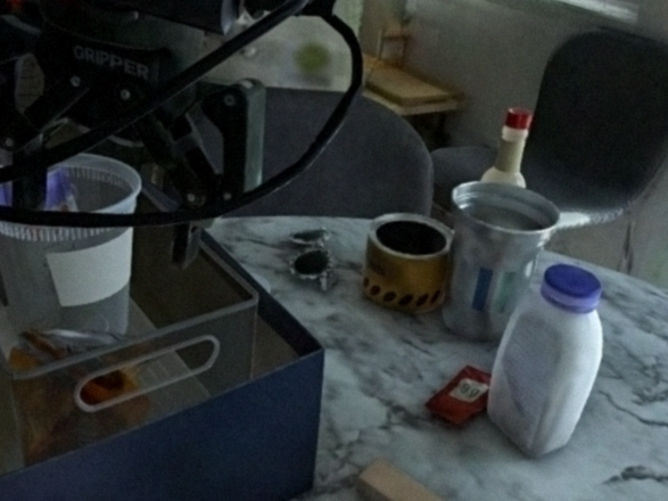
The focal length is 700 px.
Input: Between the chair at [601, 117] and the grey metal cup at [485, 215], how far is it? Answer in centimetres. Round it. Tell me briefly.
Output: Roughly 125 centimeters.
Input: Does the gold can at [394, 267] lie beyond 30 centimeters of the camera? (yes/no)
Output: yes
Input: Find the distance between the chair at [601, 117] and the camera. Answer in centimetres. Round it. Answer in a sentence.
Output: It's 174 centimeters away.
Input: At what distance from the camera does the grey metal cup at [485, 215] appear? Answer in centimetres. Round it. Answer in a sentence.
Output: The grey metal cup at [485, 215] sits about 65 centimeters away.
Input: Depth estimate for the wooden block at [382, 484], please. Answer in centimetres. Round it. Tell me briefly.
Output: Roughly 47 centimeters from the viewpoint.
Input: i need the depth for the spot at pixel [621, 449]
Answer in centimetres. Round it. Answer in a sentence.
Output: I'd estimate 54 centimeters.
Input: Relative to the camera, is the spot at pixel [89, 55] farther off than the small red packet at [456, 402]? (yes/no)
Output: no
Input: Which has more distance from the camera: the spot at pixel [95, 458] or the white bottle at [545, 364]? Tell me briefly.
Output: The white bottle at [545, 364], by depth.
